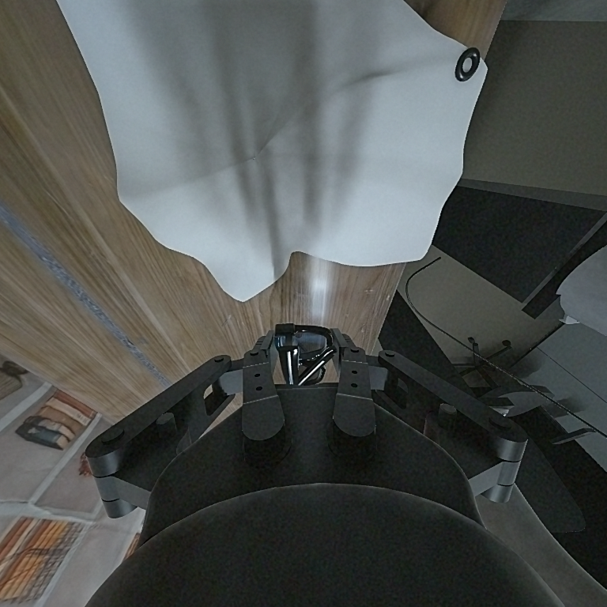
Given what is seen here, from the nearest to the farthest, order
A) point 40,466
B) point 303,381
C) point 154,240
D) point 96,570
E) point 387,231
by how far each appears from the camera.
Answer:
point 303,381, point 387,231, point 154,240, point 40,466, point 96,570

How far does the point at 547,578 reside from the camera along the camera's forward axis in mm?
308

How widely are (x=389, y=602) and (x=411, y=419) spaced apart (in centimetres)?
8.7

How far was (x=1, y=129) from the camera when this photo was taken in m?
0.166

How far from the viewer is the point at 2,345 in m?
0.347

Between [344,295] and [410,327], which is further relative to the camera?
[410,327]

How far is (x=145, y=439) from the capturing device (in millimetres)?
61

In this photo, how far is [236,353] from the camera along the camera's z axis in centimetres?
37.4

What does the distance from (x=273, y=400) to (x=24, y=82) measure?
31.5 centimetres

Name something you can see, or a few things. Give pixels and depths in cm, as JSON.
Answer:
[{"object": "black glasses", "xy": [319, 343], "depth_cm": 14.5}]

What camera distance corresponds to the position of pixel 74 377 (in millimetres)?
417

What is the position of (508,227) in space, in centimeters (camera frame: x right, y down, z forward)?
(36.2, -13.5, 32.4)

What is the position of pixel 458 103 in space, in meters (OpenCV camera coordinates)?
(0.106, -0.137, 0.126)

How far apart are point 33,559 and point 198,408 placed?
2.730ft

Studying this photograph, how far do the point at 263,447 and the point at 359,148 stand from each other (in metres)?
0.190

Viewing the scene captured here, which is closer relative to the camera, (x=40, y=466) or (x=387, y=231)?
(x=387, y=231)

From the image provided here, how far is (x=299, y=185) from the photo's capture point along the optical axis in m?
0.163

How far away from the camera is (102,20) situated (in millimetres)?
112
